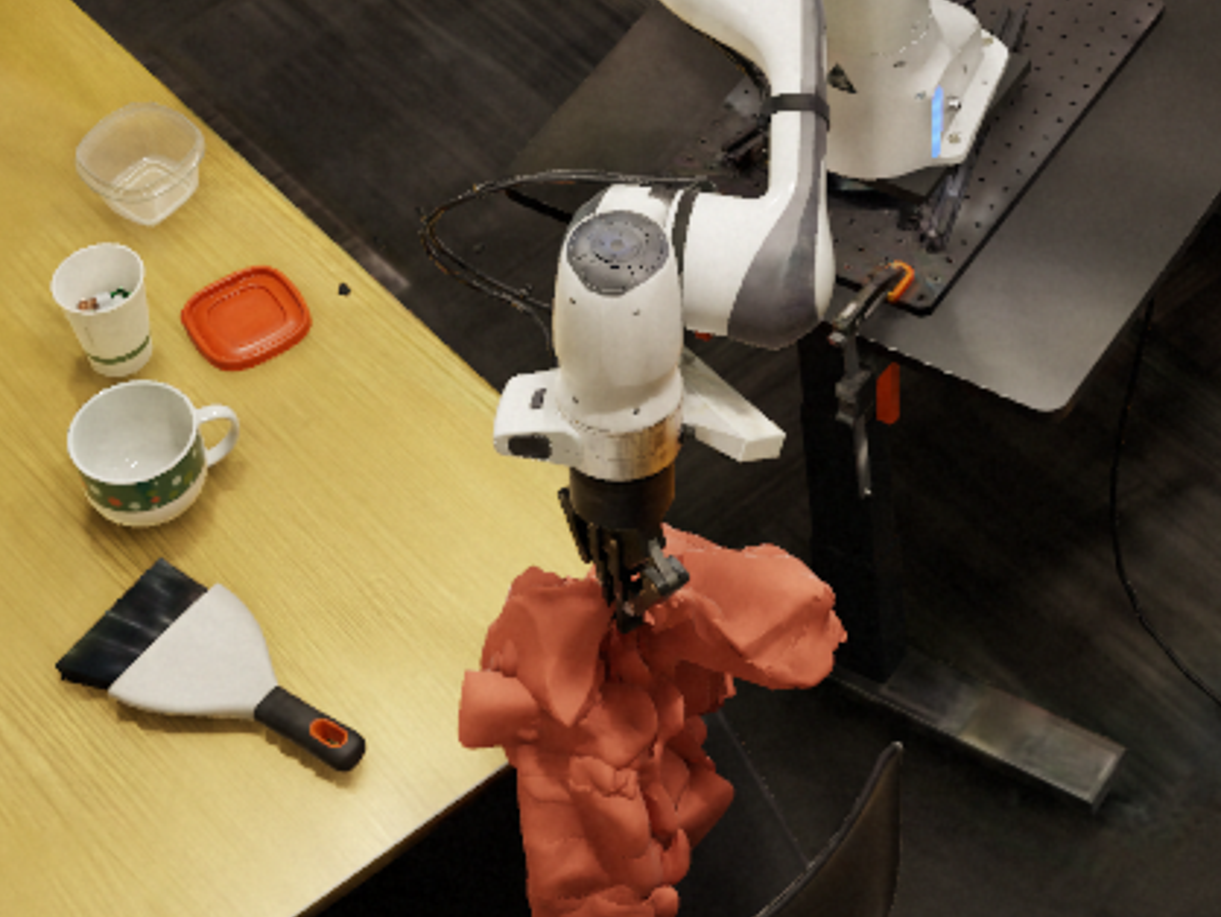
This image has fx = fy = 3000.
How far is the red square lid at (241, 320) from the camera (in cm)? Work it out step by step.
Real span ~ 11.5 cm
Edges: (193, 345), (298, 292)
Apparent span = sqrt((298 - 193)**2 + (345 - 292)**2) = 118 px
Depth = focal length * real span / apparent span = 3000 * 11.5 / 118 = 292.4 cm
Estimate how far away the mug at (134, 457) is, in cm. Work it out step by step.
Real span ~ 13.0 cm
Edges: (96, 510), (181, 394)
Apparent span = sqrt((181 - 96)**2 + (510 - 394)**2) = 144 px
Depth = focal length * real span / apparent span = 3000 * 13.0 / 144 = 270.8 cm
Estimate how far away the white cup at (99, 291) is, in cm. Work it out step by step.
Real span ~ 12.6 cm
Edges: (93, 245), (110, 376)
Apparent span = sqrt((110 - 93)**2 + (376 - 245)**2) = 132 px
Depth = focal length * real span / apparent span = 3000 * 12.6 / 132 = 286.4 cm
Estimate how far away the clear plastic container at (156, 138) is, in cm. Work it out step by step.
Real span ~ 12.0 cm
Edges: (105, 119), (186, 201)
Apparent span = sqrt((186 - 105)**2 + (201 - 119)**2) = 115 px
Depth = focal length * real span / apparent span = 3000 * 12.0 / 115 = 313.0 cm
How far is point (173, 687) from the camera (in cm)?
258.5
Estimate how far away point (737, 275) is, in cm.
204.5
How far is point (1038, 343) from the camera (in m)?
2.65
